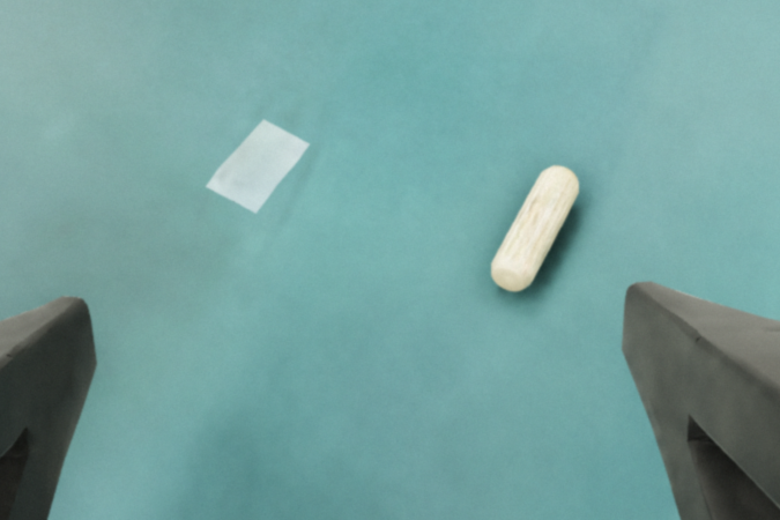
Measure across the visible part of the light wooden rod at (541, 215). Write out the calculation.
Actual size ≈ 2.5 cm
Edge pixels: (502, 288), (567, 168)
Size in the image = sqrt((567 - 502)^2 + (288 - 168)^2) = 136 px
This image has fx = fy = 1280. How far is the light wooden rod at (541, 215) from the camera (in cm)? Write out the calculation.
Distance from the camera = focal length * actual size / size in the image = 1280 * 2.5 / 136 = 23.5 cm
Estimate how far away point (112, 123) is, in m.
0.220
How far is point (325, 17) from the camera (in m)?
0.238
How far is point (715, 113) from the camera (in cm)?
24.6
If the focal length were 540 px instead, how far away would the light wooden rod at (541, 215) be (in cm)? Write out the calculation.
Distance from the camera = focal length * actual size / size in the image = 540 * 2.5 / 136 = 9.9 cm
